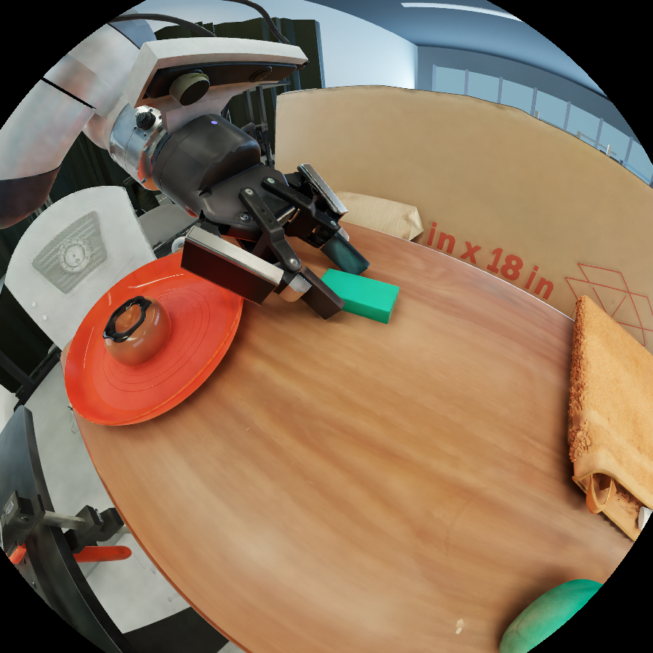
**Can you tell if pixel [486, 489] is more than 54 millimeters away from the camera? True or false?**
True

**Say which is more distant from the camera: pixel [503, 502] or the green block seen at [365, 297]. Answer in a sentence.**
The farther one is the green block seen at [365, 297].

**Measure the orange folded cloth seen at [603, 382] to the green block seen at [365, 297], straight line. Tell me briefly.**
Straight line: 189 millimeters.

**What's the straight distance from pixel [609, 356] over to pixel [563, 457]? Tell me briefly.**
Roughly 89 millimeters in a straight line.

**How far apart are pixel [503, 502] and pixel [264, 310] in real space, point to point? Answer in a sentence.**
That's roughly 211 millimeters.

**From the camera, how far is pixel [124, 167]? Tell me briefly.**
133 millimeters, roughly.

